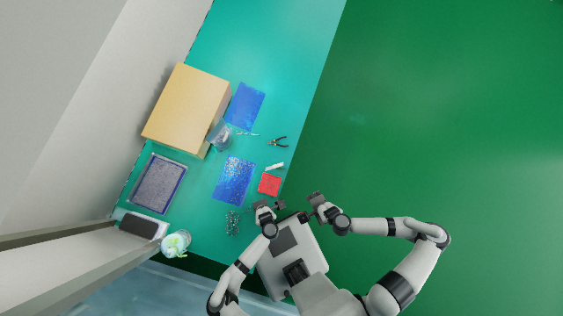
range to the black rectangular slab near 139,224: 102.6cm
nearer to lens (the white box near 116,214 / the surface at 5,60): The surface at 5,60
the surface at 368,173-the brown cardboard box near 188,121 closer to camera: The brown cardboard box near 188,121
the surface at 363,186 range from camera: 203.8cm
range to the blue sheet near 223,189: 114.8cm
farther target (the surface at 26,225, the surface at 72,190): The surface at 72,190
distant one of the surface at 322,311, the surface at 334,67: The surface at 334,67
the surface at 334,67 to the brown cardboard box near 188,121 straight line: 161.8cm
